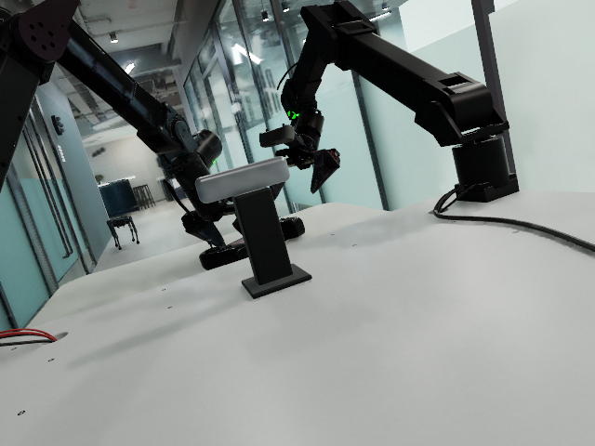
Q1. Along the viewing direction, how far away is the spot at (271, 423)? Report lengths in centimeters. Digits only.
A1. 22.8

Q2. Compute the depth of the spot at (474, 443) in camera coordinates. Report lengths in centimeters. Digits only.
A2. 18.1

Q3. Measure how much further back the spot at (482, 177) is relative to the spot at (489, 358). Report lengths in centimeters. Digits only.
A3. 31.5

